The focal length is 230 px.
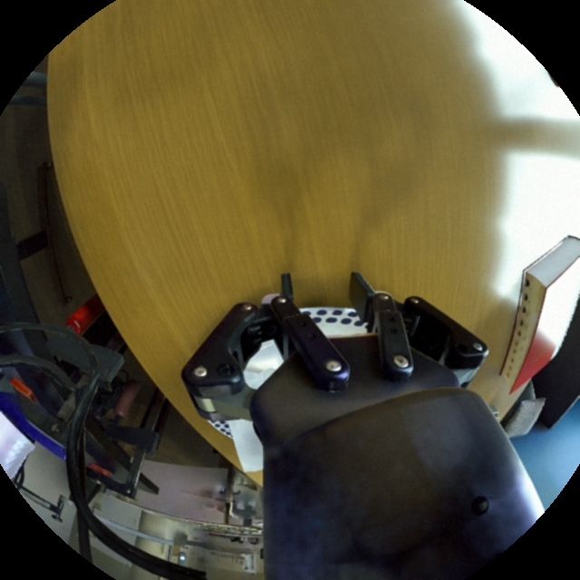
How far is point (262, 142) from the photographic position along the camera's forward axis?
134mm

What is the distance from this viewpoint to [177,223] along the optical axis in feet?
0.510

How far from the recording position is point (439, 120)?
0.123 m

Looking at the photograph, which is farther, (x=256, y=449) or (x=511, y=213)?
(x=256, y=449)

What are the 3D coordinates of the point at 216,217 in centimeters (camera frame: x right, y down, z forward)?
(-5.3, -5.2, 15.6)

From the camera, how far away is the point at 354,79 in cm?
11.1

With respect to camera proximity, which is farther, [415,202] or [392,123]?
[415,202]

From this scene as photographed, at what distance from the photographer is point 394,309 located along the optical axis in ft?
0.376

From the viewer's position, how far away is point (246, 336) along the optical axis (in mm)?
122

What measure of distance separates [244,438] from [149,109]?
37.1cm

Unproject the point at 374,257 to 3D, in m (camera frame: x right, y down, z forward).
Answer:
(0.068, -0.026, 0.177)

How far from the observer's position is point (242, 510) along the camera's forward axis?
0.805 metres

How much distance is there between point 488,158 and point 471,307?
0.162 meters

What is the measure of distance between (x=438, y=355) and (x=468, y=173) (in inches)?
6.27

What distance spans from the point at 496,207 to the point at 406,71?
0.497ft

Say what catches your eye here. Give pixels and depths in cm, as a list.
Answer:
- red book (525, 353): 20.9 cm

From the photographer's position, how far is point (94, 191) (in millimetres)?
134

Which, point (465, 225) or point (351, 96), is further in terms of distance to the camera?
point (465, 225)
